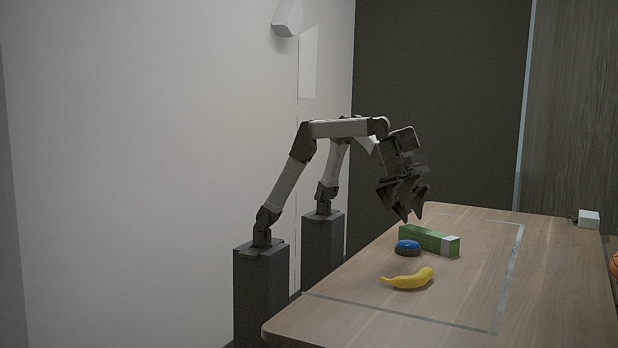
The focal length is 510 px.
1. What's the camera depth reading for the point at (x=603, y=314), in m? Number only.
1.24
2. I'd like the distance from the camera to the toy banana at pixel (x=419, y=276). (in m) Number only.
1.37
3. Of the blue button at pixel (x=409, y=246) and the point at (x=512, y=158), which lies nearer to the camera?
blue button at pixel (x=409, y=246)
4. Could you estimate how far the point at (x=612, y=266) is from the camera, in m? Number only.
1.55
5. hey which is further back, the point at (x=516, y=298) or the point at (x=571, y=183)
point at (x=571, y=183)
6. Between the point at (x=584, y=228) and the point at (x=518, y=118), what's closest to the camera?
point at (x=584, y=228)
